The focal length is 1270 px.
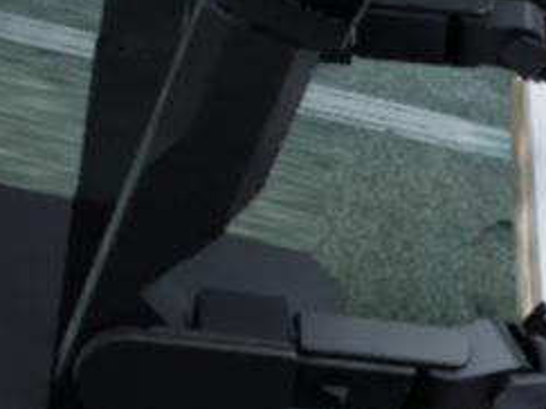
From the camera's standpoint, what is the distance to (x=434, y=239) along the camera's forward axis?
226.5 centimetres

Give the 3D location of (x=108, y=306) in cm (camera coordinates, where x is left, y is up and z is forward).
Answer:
(12.4, -7.8, 98.3)

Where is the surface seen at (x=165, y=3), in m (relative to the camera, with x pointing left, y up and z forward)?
(0.093, 0.175, 1.139)

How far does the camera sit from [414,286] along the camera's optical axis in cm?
216.3

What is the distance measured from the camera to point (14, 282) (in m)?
1.666

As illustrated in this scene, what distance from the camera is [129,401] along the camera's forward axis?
39.08 inches

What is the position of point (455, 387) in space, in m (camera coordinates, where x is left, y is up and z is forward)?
(-0.152, -0.153, 1.048)

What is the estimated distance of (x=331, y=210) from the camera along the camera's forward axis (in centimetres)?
226.6

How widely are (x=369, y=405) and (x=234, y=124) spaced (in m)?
0.280

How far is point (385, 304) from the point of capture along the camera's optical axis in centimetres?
211.7

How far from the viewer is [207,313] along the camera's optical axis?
3.345ft

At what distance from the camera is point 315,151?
7.805 ft

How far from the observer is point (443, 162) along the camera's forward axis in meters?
2.435
